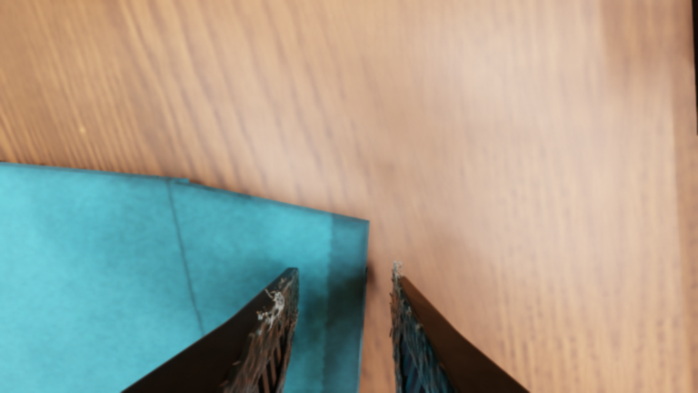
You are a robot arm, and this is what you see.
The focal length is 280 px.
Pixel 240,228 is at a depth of 10 cm.
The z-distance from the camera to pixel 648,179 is 11 cm.
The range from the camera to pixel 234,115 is 10 cm.
